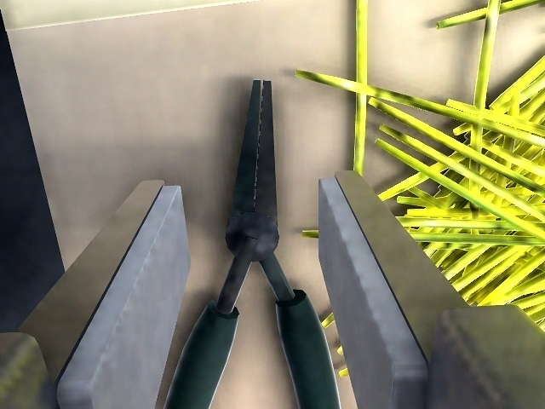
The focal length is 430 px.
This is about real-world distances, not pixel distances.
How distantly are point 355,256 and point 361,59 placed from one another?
2.14 inches

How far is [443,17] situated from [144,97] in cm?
6.7

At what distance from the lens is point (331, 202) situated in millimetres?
70

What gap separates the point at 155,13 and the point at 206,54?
0.52 inches

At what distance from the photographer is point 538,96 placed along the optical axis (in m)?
0.095

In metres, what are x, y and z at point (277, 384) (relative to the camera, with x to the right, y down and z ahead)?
(0.001, 0.050, 0.121)

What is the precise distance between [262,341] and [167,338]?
0.057 metres

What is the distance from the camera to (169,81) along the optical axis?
0.313 ft

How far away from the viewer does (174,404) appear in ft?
0.356

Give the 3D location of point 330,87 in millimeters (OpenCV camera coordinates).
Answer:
(13, -26, 97)

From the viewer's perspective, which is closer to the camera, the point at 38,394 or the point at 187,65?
the point at 38,394

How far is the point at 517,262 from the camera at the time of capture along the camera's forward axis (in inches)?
4.27

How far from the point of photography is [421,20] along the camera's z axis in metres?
0.093

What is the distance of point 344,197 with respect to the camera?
0.235ft

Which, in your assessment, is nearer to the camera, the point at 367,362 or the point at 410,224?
the point at 367,362

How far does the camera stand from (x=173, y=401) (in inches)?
4.28

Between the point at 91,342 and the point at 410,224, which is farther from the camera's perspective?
the point at 410,224
